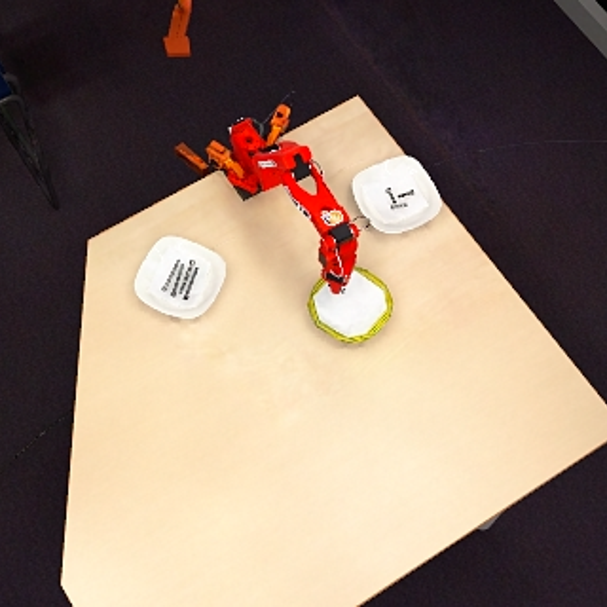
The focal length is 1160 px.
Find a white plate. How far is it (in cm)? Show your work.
Location: (427, 186)
Endpoints: (362, 212), (430, 178)
Size in pixels = sqrt((430 - 362)^2 + (212 - 178)^2) = 76 px
Real size: about 14.8 cm
Distance = focal length * real size / size in pixels = 1160 * 14.8 / 76 = 225.9 cm
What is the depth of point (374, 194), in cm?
214.4
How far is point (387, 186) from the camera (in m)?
2.16
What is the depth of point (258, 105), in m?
3.11
